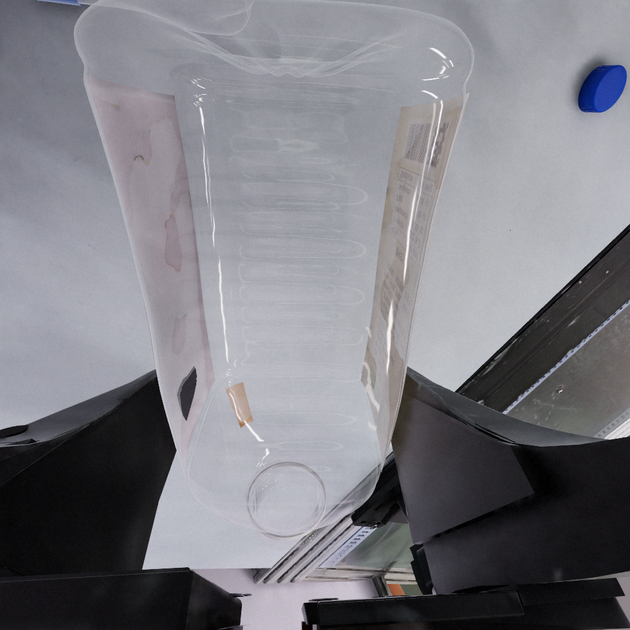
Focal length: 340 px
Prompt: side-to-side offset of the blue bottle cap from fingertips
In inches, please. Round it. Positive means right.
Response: 9

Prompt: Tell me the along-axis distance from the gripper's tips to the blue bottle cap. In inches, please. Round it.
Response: 8

